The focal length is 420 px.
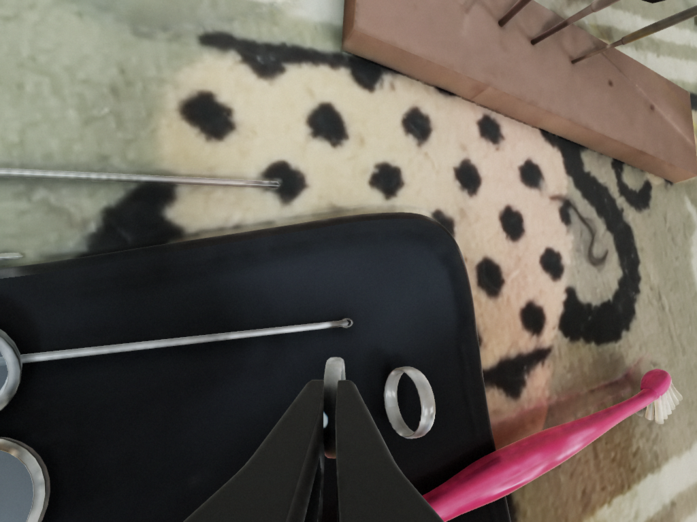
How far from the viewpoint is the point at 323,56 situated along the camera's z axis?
0.161 metres

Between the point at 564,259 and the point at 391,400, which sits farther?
the point at 564,259

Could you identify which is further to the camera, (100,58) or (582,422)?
(582,422)

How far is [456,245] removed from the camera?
0.162 metres

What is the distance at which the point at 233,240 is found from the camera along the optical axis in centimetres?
12.2

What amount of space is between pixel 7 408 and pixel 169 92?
96 millimetres

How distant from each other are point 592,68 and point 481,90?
82mm

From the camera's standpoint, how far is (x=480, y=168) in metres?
0.190

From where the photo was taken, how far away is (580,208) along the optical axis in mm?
220

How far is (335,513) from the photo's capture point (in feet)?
0.418

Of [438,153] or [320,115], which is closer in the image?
[320,115]

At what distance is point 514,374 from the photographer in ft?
0.590

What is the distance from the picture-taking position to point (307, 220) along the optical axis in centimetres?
14.7

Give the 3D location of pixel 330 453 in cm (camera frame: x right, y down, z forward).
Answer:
(-0.4, 4.0, 8.7)

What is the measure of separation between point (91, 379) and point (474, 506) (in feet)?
0.396

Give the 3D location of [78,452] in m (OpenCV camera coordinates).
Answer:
(-0.064, 0.045, 0.099)

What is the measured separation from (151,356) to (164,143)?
64mm
